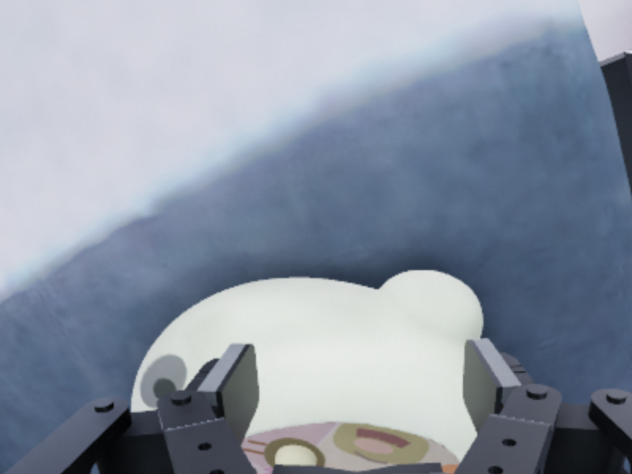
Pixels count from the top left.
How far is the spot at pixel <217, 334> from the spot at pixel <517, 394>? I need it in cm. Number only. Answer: 12.7
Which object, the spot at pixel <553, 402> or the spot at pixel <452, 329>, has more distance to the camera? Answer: spot at pixel <452, 329>
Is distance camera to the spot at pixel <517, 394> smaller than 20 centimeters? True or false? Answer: True
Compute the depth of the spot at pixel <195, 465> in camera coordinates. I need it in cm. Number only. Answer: 7.2
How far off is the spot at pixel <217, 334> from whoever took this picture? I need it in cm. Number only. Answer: 19.2
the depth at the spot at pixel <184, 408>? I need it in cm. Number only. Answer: 10.2
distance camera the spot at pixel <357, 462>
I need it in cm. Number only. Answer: 18.7
